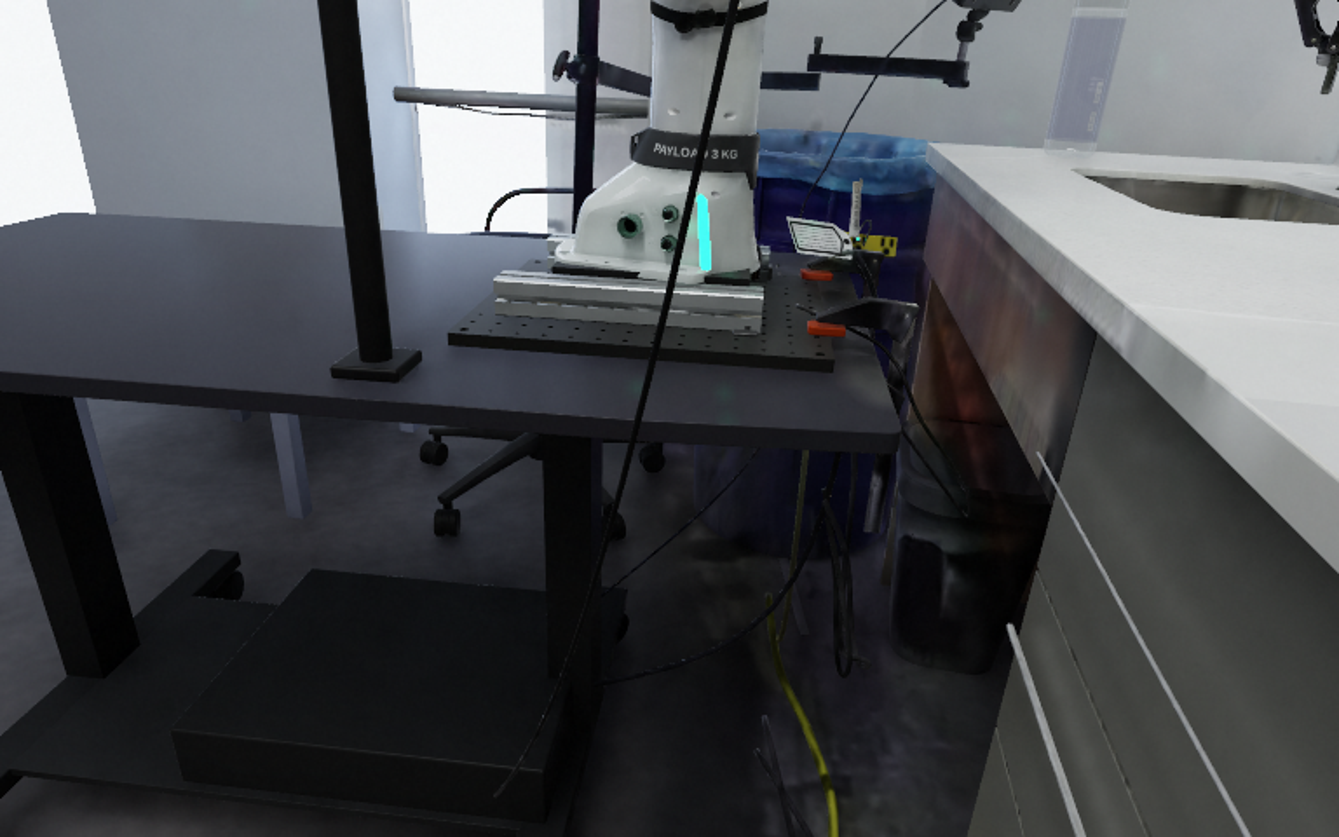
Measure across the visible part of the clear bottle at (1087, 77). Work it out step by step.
Actual size: about 7.3 cm
Edge pixels: (1060, 71), (1112, 83)
Size in the image = sqrt((1112 - 1060)^2 + (83 - 71)^2) = 53 px
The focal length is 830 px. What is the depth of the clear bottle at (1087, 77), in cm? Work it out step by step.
Depth = focal length * actual size / size in the image = 830 * 7.3 / 53 = 114.3 cm
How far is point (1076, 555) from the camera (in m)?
0.58
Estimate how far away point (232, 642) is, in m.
1.32
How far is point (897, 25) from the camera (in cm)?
186.5
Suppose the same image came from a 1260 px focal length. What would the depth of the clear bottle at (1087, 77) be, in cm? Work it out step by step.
Depth = focal length * actual size / size in the image = 1260 * 7.3 / 53 = 173.5 cm
